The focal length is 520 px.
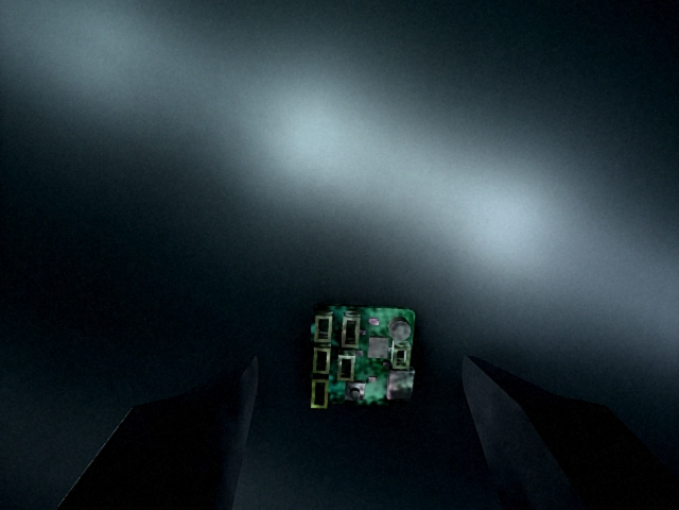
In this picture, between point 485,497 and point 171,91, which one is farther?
point 485,497

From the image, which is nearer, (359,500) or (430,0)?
(430,0)

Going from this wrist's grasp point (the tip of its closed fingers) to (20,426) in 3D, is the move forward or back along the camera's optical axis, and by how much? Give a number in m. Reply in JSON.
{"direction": "forward", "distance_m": 0.018}

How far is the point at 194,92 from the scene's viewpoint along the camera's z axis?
0.110 m

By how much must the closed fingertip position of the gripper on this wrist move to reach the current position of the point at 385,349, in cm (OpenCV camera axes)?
(0.6, -0.2, 1.0)

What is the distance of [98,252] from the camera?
118 millimetres

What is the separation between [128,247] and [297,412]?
2.17 inches

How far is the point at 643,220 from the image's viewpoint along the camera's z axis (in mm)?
115

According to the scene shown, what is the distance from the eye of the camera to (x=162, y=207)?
0.116 meters

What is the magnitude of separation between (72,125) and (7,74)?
16 mm

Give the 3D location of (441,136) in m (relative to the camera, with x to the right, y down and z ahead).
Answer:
(0.022, -0.025, 0.112)

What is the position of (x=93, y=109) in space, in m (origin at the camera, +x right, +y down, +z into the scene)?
(-0.052, -0.031, 0.111)

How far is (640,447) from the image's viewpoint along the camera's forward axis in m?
0.064

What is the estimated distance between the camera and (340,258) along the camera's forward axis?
0.118m

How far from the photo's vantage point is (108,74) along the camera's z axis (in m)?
0.110

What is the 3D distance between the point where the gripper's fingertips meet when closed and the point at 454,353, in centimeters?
2.6

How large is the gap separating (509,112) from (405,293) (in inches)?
1.78

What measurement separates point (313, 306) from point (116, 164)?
5.3 cm

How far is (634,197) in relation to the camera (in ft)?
0.375

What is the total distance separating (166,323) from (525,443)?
0.273 feet

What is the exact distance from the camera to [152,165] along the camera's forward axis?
0.114m

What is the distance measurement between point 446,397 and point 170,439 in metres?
0.077

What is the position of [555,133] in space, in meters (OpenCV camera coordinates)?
(0.046, -0.026, 0.111)

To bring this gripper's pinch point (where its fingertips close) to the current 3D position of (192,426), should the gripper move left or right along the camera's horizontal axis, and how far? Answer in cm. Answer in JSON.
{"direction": "left", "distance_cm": 2.3}
